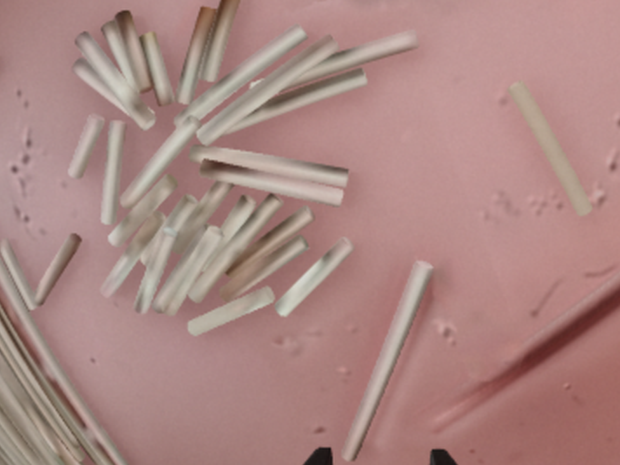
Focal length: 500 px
Q1. is the long white stick @ x=422, y=272 further away than 22 cm from cam
(yes/no)
A1. no

Q2. Give the 3D distance separating the long white stick @ x=422, y=272 and pixel x=366, y=47. Use cm.
A2. It's about 6.1 cm.

Q3. How far into the scene is pixel x=215, y=239, counting from the camera (cm)?
A3. 13.5 cm or so.

Q4. Give me the direct distance from pixel x=215, y=239 to pixel x=209, y=148. Use cm.
A4. Looks like 2.4 cm.

